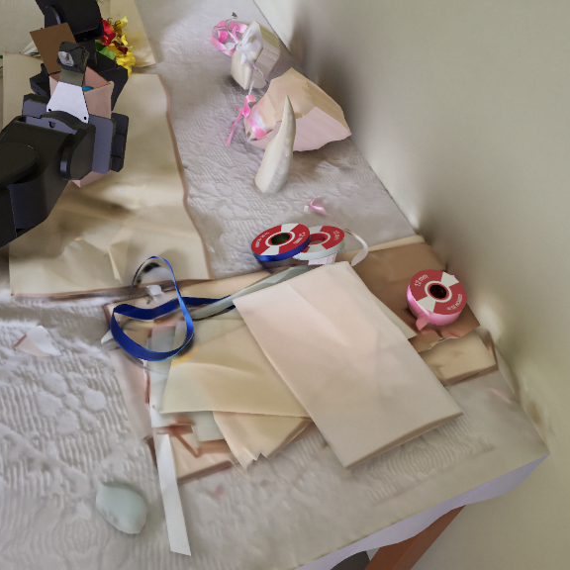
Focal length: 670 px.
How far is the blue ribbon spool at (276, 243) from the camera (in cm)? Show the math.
Real size ≈ 9.2 cm
Edges: (253, 251), (309, 233)
Size in the image = √((309 − 253)² + (251 − 233)²) = 59 px
Depth = focal length × real size ÷ size in the image = 670 × 9.2 ÷ 59 = 104.5 cm
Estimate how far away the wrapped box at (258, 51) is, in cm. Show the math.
Real size ≈ 11.5 cm
Edges: (230, 67), (278, 42)
Size in the image = √((278 − 230)² + (67 − 42)²) = 54 px
Depth = focal length × real size ÷ size in the image = 670 × 11.5 ÷ 54 = 142.7 cm
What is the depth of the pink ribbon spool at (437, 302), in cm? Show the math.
Real size ≈ 9.5 cm
Edges: (423, 270), (447, 324)
Size in the image = √((447 − 423)² + (324 − 270)²) = 59 px
Depth = focal length × real size ÷ size in the image = 670 × 9.5 ÷ 59 = 107.9 cm
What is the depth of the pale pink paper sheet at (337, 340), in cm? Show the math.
Real size ≈ 28.8 cm
Edges: (298, 275), (401, 444)
Size in the image = √((401 − 298)² + (444 − 275)²) = 198 px
Depth = focal length × real size ÷ size in the image = 670 × 28.8 ÷ 198 = 97.5 cm
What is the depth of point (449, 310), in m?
1.003
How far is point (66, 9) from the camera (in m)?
1.000
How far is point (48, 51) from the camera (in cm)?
97.6
